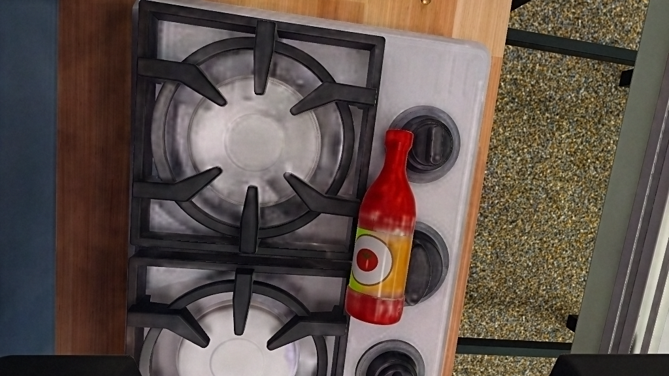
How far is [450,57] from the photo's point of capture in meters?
0.22

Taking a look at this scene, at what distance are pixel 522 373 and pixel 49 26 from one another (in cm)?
109.9

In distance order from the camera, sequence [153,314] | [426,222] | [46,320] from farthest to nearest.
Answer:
1. [426,222]
2. [153,314]
3. [46,320]

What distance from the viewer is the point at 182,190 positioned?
0.19 meters

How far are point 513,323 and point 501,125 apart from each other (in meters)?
0.49

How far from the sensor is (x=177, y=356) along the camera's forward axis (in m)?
0.22

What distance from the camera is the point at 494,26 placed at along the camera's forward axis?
0.23 m

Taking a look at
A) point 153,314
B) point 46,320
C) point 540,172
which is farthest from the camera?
point 540,172

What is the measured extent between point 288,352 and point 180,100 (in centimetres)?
16.9

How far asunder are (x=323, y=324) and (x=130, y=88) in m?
0.18

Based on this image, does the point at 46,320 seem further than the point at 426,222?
No

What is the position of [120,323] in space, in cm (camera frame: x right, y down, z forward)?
(-13.9, 8.8, 23.1)

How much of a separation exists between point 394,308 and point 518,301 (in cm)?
82.6

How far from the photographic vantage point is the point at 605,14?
79.0 cm

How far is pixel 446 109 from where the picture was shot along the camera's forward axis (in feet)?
0.73

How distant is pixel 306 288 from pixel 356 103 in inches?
4.76

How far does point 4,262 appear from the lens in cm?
13.7

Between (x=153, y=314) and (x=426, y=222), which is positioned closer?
(x=153, y=314)

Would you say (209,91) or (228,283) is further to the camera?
(228,283)

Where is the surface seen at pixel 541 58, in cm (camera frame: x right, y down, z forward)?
(46.1, -28.8, 78.7)

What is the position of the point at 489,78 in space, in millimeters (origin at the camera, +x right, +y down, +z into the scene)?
(103, -73, 236)

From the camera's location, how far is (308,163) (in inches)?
8.32

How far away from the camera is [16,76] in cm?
13.4
